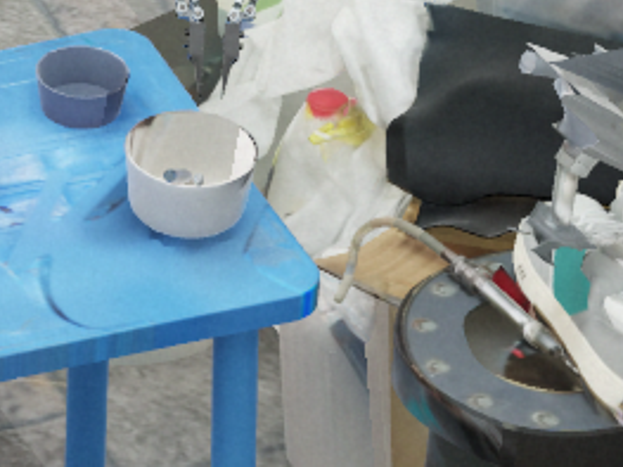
The small dark grey container located at 74,81 width?

0.07 metres

Depth to the white container located at 162,207, please.

3.36 metres

